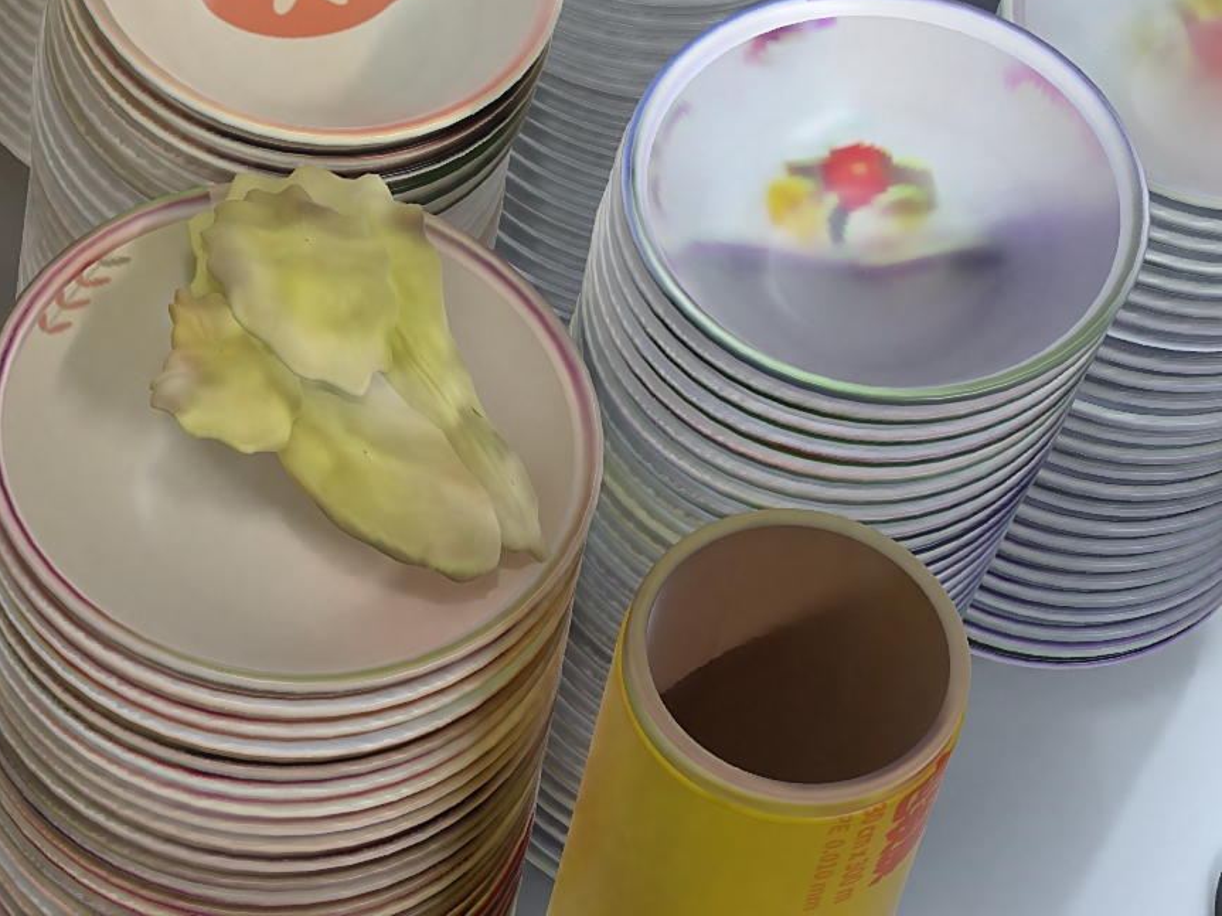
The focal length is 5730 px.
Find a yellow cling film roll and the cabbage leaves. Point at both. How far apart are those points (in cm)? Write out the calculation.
Yellow cling film roll: at (799, 636), depth ~ 142.7 cm
Cabbage leaves: at (327, 329), depth ~ 142.1 cm
Gap across the image ~ 14.0 cm
Depth gap = 142.7 - 142.1 = 0.6 cm
Distance = sqrt(gap across the image**2 + depth gap**2) = sqrt(14.0**2 + 0.6**2) = 14.0 cm
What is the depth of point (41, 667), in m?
1.423
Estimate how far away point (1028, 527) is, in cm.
165.0
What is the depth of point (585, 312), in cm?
146.5
